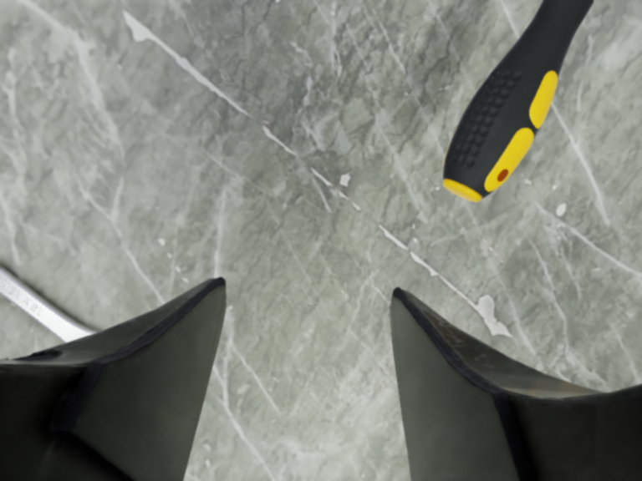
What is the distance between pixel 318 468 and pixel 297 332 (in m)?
0.098

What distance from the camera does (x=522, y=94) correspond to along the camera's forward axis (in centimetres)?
17.7

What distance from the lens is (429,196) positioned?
28.2cm

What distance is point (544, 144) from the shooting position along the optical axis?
0.278 metres

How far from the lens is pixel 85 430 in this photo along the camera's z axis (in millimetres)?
67

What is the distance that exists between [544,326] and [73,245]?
32.0 cm

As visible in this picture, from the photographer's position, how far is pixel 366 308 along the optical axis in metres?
0.289

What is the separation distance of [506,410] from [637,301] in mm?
288

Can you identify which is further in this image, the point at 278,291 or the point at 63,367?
the point at 278,291

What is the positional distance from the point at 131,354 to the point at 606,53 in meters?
0.321

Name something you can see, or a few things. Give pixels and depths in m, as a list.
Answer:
- silver wrench [30,301]: 0.286 m

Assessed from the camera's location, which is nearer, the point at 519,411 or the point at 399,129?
the point at 519,411

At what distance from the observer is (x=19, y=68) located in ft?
0.916

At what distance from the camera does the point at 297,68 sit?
277mm

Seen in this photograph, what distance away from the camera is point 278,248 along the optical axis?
0.941 feet

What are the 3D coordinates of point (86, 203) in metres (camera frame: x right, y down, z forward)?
(-0.156, -0.025, 0.286)

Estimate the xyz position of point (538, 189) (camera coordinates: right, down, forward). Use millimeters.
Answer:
(142, -33, 281)
